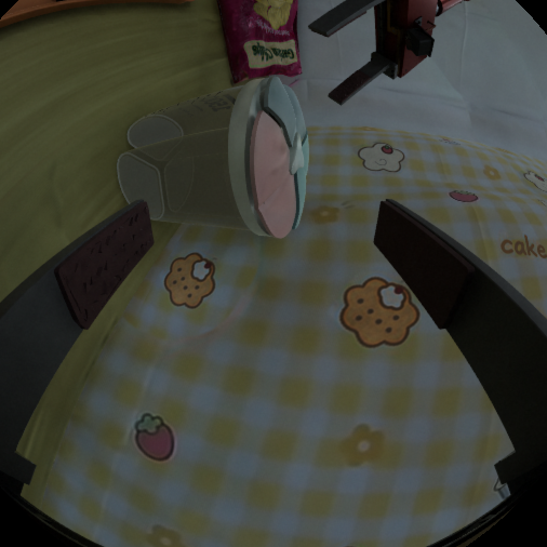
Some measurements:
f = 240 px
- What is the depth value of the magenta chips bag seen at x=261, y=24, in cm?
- It's 26.2cm away.
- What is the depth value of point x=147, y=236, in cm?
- It's 9.0cm away.
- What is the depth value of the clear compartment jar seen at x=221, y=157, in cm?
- It's 13.8cm away.
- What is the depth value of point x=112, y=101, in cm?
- It's 14.9cm away.
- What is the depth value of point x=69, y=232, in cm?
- It's 14.8cm away.
